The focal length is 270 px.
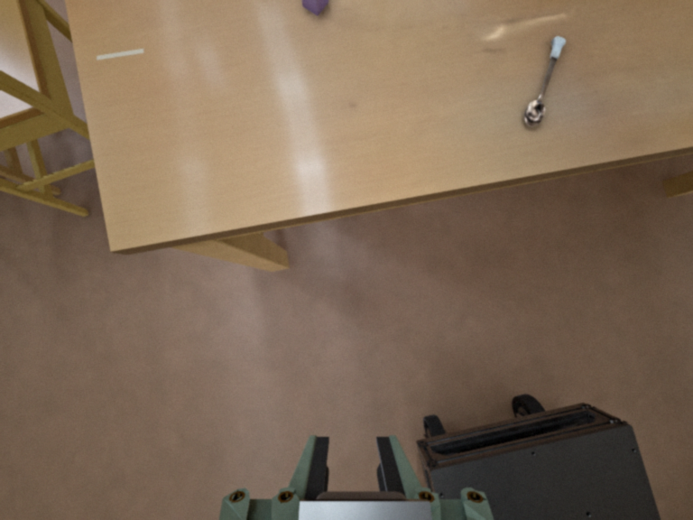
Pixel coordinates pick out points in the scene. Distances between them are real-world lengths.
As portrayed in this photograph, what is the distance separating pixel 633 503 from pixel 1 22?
1999mm

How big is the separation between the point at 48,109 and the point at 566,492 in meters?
1.606

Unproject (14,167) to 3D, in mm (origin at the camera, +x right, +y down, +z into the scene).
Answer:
(-1213, -338, 990)

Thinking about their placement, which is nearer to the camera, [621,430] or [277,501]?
[277,501]

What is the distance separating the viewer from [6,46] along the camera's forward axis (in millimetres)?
684

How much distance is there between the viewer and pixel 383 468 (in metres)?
0.135

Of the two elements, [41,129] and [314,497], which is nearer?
[314,497]

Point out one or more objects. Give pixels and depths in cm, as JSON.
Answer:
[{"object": "silver spoon", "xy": [537, 107], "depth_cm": 38.3}]

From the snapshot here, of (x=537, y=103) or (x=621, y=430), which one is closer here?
(x=537, y=103)

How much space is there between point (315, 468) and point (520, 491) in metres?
0.840

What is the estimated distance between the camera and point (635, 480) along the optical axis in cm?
67.4

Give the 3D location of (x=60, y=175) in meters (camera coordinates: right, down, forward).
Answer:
(-0.950, -0.280, 0.897)

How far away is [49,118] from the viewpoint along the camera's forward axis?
704 mm

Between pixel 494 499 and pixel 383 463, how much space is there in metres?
0.799

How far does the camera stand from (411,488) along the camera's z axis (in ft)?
0.393

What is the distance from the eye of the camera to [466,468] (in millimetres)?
676

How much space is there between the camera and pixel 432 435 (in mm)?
899

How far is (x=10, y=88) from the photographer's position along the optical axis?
0.598 m
